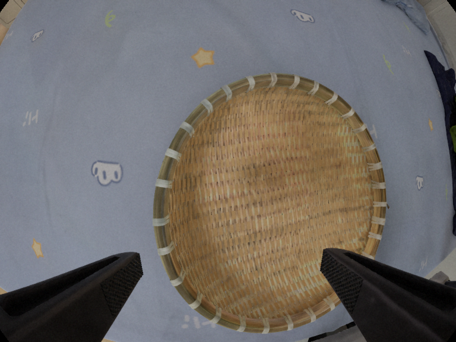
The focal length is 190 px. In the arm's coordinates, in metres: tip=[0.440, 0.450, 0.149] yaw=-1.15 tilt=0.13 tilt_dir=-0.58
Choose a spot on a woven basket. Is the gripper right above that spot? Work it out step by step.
Woven basket: pixel (321, 307)
Spot straight below the gripper: (213, 207)
Offset right in the image ≈ 0.119 m
Offset up in the image ≈ -0.117 m
Image right, in the arm's axes = (cos(yaw), sin(yaw)) = (cos(-1.15), sin(-1.15)) = (0.408, -0.913)
Image up, in the arm's axes = (-sin(yaw), cos(yaw)) = (0.913, 0.408)
Move = offset right · image right + offset up · image up = 0.119 · (0.408, -0.913) + (-0.117) · (0.913, 0.408) = (-0.058, -0.156) m
Target = tip + move = (0.440, 0.450) + (-0.058, -0.156) = (0.382, 0.294) m
Length of the move = √((-0.058)² + (-0.156)²) = 0.166 m
Lined up (within 0.02 m)? 0.166 ≥ 0.02, so no
